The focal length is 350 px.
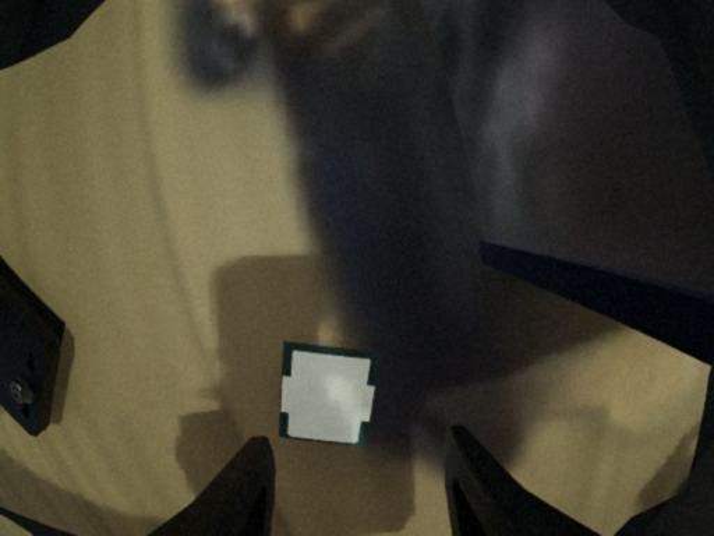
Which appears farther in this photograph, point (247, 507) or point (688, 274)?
point (247, 507)

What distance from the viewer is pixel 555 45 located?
2.06 inches

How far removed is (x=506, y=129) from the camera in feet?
0.28

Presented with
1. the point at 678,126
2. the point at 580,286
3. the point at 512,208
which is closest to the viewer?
the point at 678,126

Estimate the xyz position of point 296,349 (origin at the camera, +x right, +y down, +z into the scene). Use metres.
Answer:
(-0.023, 0.031, 0.130)

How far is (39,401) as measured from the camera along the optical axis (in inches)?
4.26

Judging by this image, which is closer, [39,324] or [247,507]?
[247,507]

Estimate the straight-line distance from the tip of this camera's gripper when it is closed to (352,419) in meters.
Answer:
0.04

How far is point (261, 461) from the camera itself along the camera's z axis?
0.08 m

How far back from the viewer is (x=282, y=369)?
0.13 m

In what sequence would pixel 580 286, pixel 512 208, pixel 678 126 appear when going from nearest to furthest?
1. pixel 678 126
2. pixel 580 286
3. pixel 512 208

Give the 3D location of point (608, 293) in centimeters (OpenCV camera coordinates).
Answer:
(4.8, 0.5, 5.6)

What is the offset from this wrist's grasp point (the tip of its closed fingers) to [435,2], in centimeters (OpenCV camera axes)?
(2.7, -14.6, 0.3)

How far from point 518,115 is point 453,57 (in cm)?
4.2

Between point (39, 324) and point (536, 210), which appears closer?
point (536, 210)

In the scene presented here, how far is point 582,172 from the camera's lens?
0.06m

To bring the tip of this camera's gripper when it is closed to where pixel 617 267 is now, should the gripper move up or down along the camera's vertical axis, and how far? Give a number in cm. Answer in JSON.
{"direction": "up", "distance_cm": 5.2}

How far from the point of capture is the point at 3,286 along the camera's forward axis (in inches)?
4.12

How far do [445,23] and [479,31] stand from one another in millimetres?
25

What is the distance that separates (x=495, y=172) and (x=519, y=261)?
0.03 m

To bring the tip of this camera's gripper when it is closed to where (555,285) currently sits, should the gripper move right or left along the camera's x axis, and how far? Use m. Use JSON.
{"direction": "right", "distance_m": 0.048}

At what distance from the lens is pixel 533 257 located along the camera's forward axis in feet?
0.28

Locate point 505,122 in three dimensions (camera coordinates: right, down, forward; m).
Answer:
(0.041, -0.040, 0.085)

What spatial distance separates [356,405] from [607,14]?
0.459ft

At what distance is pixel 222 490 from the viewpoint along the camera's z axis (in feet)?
0.21

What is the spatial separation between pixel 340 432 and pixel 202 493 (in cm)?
7.9

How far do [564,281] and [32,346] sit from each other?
0.19 meters
